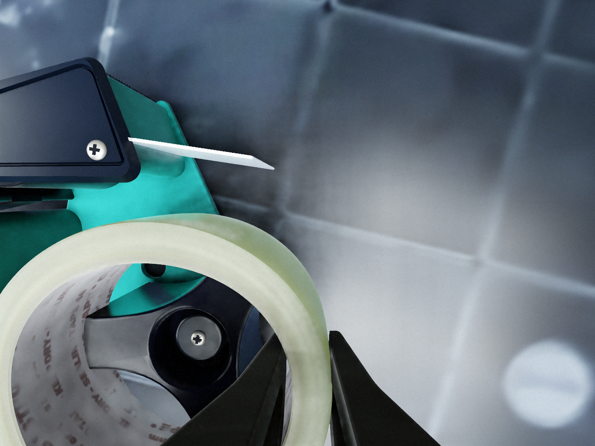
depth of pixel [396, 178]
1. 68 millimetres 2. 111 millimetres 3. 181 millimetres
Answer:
3
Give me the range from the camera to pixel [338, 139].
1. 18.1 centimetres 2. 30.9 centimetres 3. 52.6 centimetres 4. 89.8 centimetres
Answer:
1
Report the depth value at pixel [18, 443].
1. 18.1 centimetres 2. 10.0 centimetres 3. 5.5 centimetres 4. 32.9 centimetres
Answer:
2
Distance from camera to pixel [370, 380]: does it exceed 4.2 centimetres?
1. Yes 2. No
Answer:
1
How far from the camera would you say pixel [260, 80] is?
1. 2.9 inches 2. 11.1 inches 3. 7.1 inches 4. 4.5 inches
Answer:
3
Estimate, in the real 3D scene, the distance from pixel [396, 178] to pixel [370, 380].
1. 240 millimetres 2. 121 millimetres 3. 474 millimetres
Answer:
2
